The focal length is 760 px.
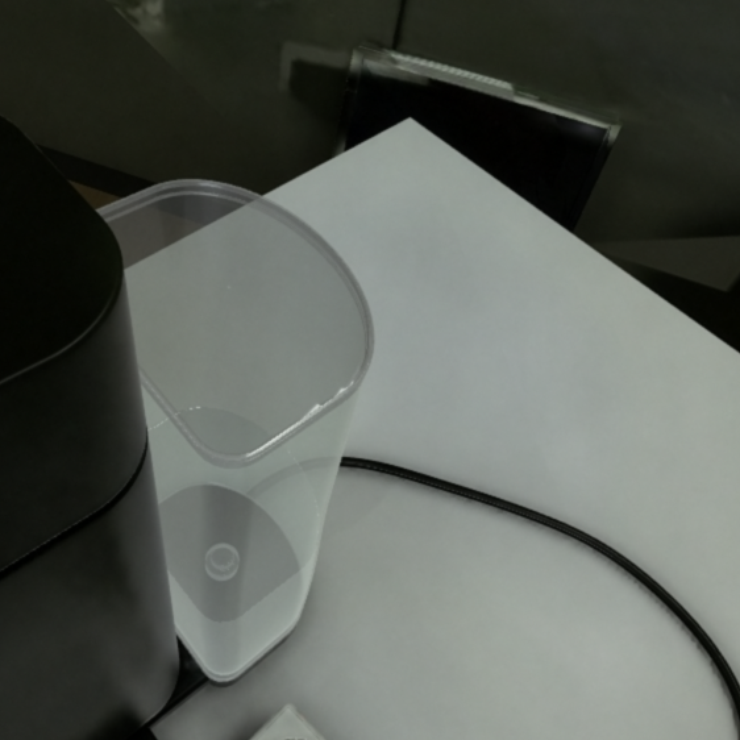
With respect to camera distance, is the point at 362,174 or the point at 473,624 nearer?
the point at 473,624

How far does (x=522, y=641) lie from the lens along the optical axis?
1.381 ft

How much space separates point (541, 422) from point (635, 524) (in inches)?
3.43

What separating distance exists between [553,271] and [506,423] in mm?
156

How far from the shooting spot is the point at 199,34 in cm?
126.2

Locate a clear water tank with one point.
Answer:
(231, 524)

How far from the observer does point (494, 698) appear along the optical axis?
40.0 cm

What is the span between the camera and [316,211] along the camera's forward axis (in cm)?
59.8

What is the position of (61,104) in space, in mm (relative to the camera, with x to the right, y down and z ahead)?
(-592, -508, 1455)

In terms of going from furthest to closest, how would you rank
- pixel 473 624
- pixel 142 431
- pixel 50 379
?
1. pixel 473 624
2. pixel 142 431
3. pixel 50 379

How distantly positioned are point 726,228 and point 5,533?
4.303ft

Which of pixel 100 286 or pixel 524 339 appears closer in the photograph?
pixel 100 286

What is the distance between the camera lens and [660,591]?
0.446m

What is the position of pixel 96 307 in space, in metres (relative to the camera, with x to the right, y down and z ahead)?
(-0.051, -0.012, 0.140)

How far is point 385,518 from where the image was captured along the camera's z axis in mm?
451

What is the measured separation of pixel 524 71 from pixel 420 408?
831 mm

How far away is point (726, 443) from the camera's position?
529mm

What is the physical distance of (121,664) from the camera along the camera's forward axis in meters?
0.268
